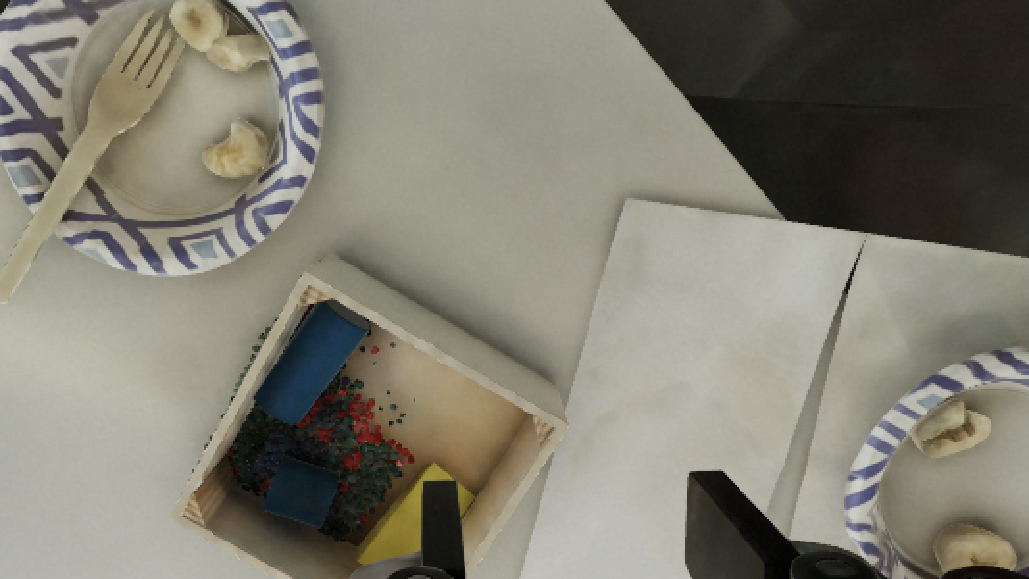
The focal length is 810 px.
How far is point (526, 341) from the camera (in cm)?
40.4
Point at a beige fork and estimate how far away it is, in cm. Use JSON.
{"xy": [120, 104], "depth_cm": 37.4}
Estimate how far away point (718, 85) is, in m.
1.070
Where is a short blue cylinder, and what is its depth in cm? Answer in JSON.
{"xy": [289, 491], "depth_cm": 39.0}
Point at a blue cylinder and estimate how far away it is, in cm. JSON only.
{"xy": [291, 385], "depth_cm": 37.8}
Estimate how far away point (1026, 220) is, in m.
0.540
